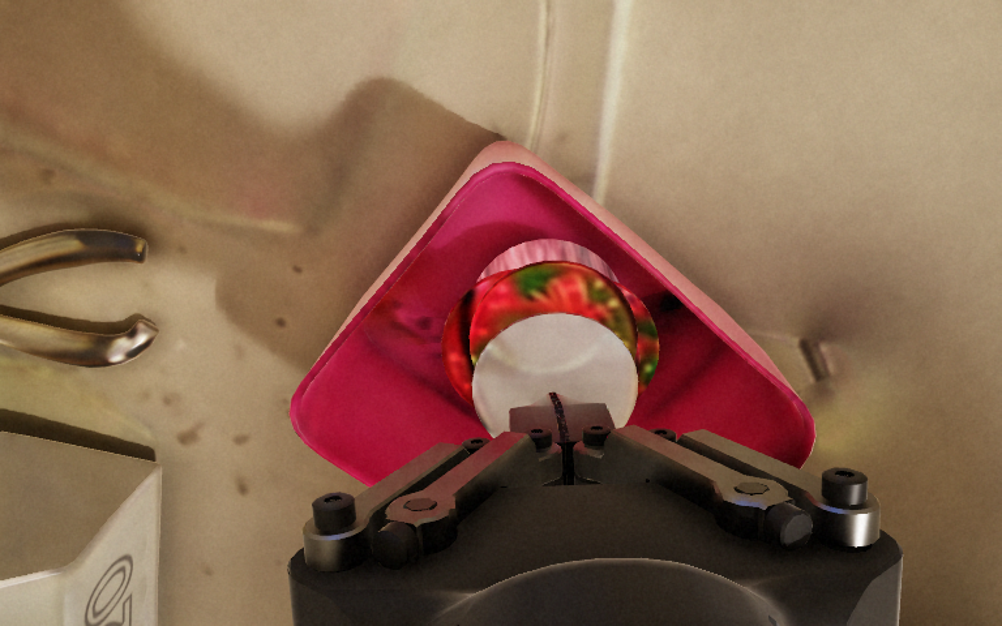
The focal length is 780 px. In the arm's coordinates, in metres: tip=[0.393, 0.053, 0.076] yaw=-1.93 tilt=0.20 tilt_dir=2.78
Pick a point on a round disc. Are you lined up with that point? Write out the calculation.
Round disc: pixel (463, 376)
Where the gripper would land: (548, 377)
Error right in the image ≈ -0.028 m
Error up in the image ≈ -0.001 m
Image right, in the arm's axes = (cos(yaw), sin(yaw)) = (cos(-1.93), sin(-1.93)) = (-0.352, -0.936)
Image up, in the arm's axes = (-sin(yaw), cos(yaw)) = (0.936, -0.352)
Move = error right · image right + error up · image up = -0.028 · (-0.352, -0.936) + (-0.001) · (0.936, -0.352) = (0.009, 0.027) m
Goal = tip + move = (0.393, 0.053) + (0.009, 0.027) = (0.402, 0.080) m
Distance to move = √(0.009² + 0.027²) = 0.028 m
Lined up (within 0.02 m)? 0.028 ≥ 0.02, so no
